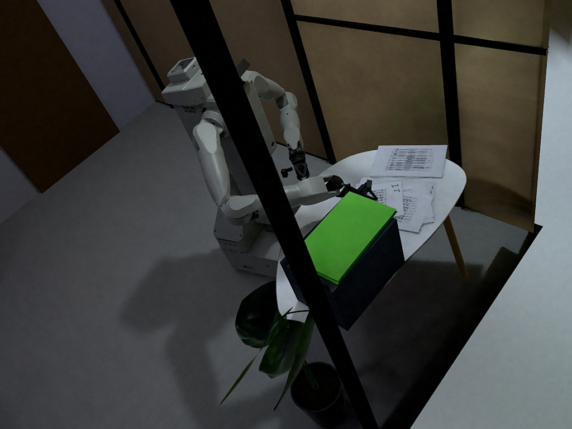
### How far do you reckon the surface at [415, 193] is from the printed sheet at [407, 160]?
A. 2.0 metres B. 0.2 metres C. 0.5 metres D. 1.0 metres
B

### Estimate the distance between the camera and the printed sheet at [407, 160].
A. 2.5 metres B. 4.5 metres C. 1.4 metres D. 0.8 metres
A

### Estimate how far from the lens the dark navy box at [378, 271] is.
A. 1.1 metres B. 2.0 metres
B

